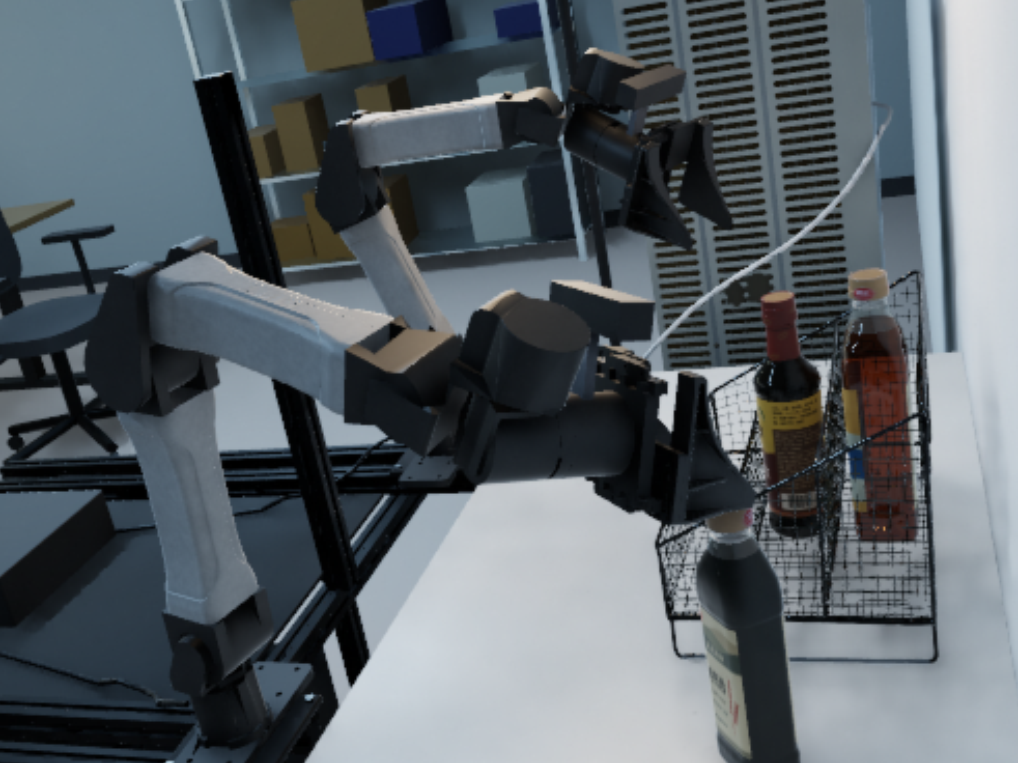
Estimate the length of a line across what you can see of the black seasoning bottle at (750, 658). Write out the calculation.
Actual span: about 6.5 cm
Opposite edges: (707, 664), (787, 653)
Span in pixels = sqrt((787 - 707)^2 + (664 - 653)^2) = 81 px
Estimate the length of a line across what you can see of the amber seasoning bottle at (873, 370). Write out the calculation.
Actual span: about 6.0 cm
Opposite edges: (840, 373), (909, 367)
Span in pixels = sqrt((909 - 840)^2 + (373 - 367)^2) = 69 px
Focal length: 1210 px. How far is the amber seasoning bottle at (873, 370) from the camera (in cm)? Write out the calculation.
Depth = focal length * actual span / span in pixels = 1210 * 6.0 / 69 = 105.2 cm
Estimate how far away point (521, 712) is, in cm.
109.8
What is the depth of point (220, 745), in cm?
108.4
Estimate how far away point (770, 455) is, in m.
1.180
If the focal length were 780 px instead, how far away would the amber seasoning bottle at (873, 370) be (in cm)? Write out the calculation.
Depth = focal length * actual span / span in pixels = 780 * 6.0 / 69 = 67.8 cm
